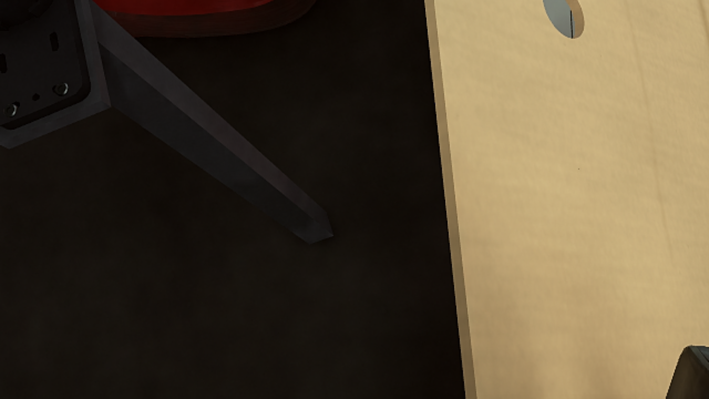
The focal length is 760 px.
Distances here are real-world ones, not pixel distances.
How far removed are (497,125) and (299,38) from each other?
123.7 centimetres

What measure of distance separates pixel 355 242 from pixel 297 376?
22.8 centimetres

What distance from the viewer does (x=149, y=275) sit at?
1290 mm

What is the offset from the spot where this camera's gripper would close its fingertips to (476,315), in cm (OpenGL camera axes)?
(2.4, 0.6, -2.6)

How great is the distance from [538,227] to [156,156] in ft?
4.169

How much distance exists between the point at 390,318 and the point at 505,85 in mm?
1047

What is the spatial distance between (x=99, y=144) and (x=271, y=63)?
35.2 centimetres

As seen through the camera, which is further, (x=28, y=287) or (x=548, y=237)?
(x=28, y=287)

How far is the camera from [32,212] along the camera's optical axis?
4.525 ft

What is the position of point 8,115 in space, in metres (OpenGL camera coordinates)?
(-0.229, 0.055, -0.501)

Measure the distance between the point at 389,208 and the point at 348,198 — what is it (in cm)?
7.1

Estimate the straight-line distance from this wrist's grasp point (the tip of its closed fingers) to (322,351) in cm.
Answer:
110.7

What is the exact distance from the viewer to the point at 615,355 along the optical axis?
0.142m

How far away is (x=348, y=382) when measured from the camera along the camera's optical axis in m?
1.161

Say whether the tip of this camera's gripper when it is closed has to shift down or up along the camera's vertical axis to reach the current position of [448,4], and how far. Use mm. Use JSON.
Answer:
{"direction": "up", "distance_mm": 61}

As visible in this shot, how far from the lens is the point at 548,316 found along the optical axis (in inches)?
5.27

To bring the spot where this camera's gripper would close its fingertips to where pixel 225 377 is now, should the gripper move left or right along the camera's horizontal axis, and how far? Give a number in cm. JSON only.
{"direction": "left", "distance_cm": 20.2}

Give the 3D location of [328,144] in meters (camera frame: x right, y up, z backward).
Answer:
(-0.044, 0.092, -1.273)

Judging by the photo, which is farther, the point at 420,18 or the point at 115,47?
the point at 420,18

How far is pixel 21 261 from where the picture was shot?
1358 mm

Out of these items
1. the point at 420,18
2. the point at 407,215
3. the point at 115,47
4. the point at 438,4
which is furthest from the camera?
the point at 420,18

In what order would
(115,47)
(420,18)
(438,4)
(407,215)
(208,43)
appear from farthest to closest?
(208,43) → (420,18) → (407,215) → (115,47) → (438,4)

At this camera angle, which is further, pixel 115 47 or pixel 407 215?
pixel 407 215

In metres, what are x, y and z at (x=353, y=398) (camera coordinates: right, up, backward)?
(-0.001, -0.302, -1.152)

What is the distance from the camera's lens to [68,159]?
139.1cm

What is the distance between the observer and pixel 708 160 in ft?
0.601

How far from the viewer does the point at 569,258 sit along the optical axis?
14.2cm
